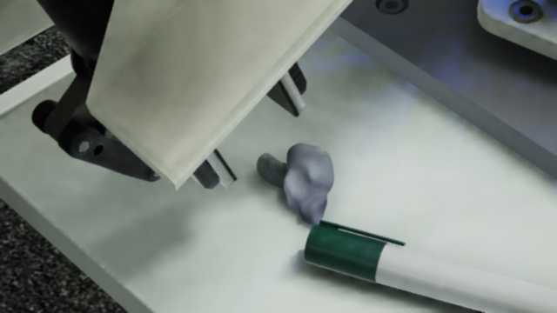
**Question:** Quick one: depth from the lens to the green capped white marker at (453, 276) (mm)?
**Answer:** Approx. 594 millimeters

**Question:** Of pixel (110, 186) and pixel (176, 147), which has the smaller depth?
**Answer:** Pixel (176, 147)

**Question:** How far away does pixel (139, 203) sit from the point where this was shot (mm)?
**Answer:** Approx. 659 millimeters

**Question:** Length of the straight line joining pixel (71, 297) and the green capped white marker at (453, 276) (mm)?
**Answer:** Approx. 973 millimeters

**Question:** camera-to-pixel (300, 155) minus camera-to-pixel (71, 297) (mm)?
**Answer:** Approx. -874 millimeters

